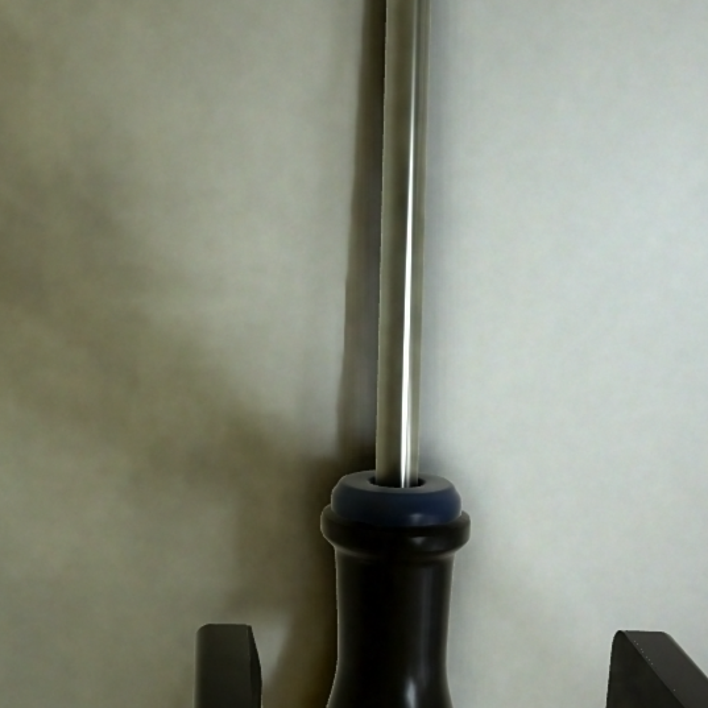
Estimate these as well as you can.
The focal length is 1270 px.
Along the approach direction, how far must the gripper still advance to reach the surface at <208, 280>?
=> 48 mm
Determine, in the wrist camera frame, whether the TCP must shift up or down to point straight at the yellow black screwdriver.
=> up
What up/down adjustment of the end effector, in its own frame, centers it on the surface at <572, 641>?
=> 14 mm down
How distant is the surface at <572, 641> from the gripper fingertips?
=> 60 mm
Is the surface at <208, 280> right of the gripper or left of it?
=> left
